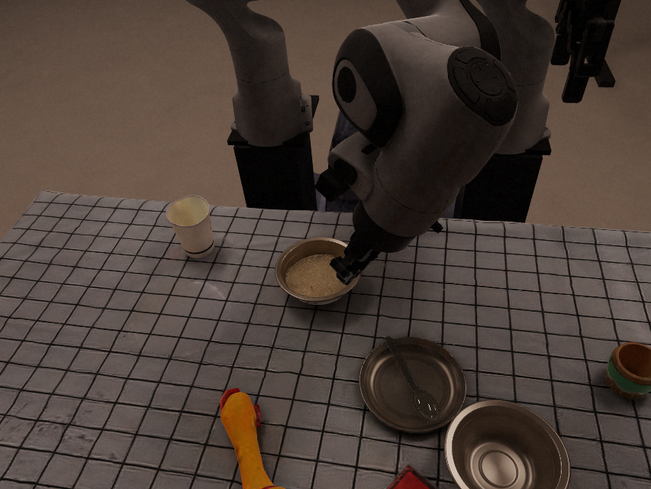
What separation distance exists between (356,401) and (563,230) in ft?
1.542

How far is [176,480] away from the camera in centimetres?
62.0

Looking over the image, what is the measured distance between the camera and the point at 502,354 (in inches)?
28.12

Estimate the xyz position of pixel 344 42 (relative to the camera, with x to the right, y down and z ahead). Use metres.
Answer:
(0.018, -0.189, 0.484)

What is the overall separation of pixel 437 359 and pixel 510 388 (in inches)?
3.89

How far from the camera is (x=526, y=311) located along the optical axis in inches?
30.03

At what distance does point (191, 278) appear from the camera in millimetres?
854

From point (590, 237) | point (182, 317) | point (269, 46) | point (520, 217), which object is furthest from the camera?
point (520, 217)

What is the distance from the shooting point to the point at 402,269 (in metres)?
0.838

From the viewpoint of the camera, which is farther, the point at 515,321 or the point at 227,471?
the point at 515,321

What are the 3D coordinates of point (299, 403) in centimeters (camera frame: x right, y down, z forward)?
(-3.4, 21.0, 68.1)

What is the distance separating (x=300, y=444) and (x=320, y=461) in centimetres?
3.4

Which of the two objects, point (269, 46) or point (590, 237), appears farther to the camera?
point (269, 46)

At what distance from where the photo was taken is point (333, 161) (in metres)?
0.544

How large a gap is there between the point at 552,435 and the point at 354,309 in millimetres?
315

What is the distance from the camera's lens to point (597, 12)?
55.6cm

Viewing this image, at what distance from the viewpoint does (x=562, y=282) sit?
0.797 meters
